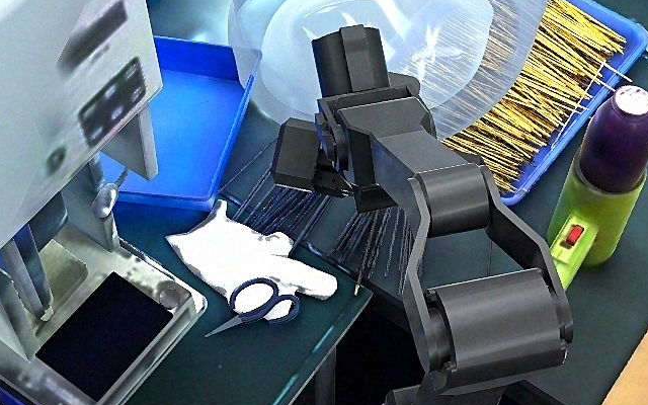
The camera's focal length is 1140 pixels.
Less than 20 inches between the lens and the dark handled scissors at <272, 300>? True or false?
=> false
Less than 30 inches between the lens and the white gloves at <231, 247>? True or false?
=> false
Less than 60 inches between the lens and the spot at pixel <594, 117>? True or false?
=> true
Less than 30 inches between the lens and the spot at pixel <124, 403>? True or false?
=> false
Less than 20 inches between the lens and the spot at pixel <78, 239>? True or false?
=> false
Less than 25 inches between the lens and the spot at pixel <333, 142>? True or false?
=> false
